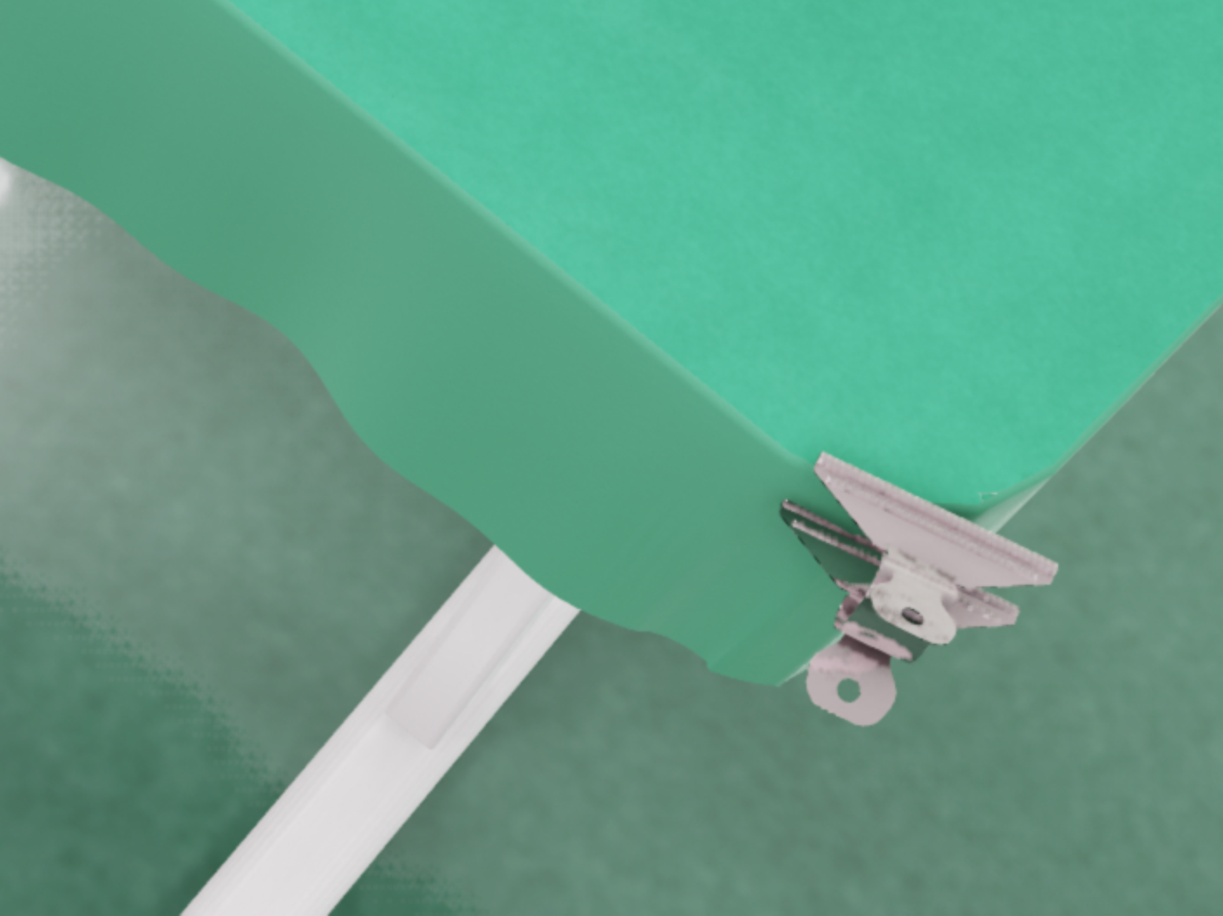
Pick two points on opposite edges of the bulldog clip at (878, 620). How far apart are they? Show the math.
Real size ≈ 7.5 cm
Opposite edges: (834, 714), (934, 504)
Size in the image = √((934 − 834)² + (714 − 504)²) = 233 px
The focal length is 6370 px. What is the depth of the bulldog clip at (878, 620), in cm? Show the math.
Distance from the camera = focal length × real size / size in the image = 6370 × 7.5 / 233 = 205.0 cm
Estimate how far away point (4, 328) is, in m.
2.839
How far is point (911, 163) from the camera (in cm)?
209.9
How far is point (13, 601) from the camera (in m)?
2.773
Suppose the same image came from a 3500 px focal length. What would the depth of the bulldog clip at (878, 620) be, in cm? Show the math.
Distance from the camera = focal length × real size / size in the image = 3500 × 7.5 / 233 = 112.7 cm
